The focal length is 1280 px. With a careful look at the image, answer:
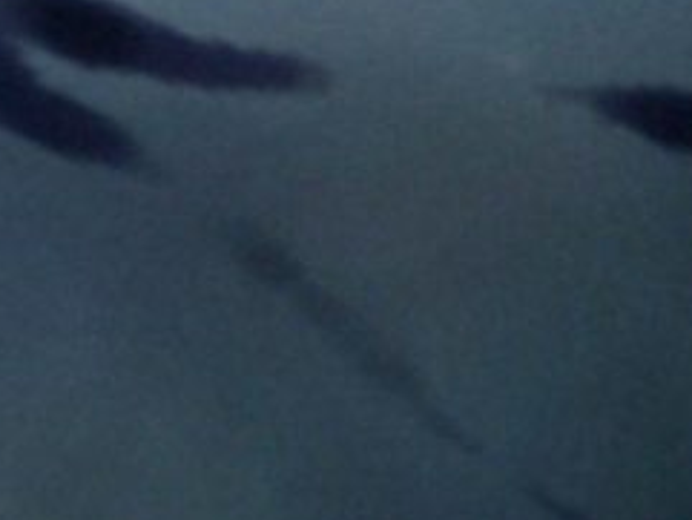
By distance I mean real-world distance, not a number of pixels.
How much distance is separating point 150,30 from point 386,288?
1.44 inches

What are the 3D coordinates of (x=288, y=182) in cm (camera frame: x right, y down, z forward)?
(-0.6, -0.8, 12.7)

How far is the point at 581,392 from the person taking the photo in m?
0.131

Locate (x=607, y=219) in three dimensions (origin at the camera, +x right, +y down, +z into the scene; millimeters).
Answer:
(26, -4, 131)

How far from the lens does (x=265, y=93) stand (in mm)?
130

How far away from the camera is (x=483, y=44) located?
133 mm

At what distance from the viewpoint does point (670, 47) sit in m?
0.132

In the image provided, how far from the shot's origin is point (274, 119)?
12.9 centimetres

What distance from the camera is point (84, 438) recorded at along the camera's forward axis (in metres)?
0.120

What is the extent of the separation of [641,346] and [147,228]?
0.051m

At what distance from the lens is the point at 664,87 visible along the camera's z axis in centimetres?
13.2

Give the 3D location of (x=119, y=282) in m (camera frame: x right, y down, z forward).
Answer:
(-0.022, 0.002, 0.123)

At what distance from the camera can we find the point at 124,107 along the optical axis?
5.09 inches

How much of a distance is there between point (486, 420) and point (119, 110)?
0.160 ft

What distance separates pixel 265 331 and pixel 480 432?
2.4cm

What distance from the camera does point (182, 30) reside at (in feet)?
0.435

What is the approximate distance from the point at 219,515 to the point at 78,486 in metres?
0.014

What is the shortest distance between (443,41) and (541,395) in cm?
3.8
